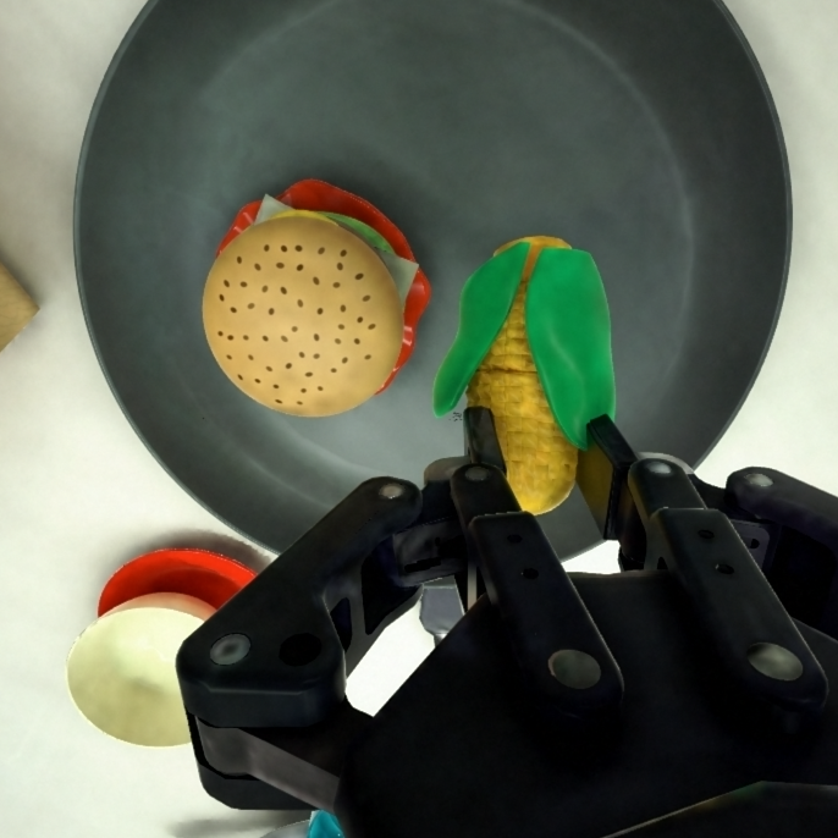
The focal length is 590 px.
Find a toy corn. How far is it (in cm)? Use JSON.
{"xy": [551, 291], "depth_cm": 15.7}
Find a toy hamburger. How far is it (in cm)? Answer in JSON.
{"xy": [318, 308], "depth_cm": 17.7}
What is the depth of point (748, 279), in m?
0.219
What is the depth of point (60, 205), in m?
0.232
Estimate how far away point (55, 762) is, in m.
0.357
